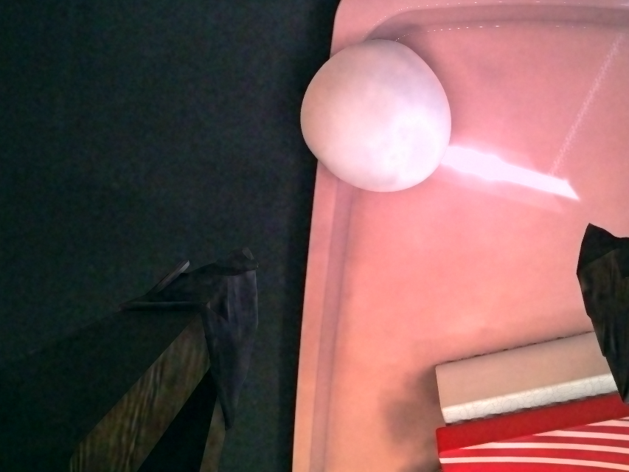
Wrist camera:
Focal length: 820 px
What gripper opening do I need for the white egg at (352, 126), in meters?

0.038 meters

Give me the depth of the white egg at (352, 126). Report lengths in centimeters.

19.6 centimeters

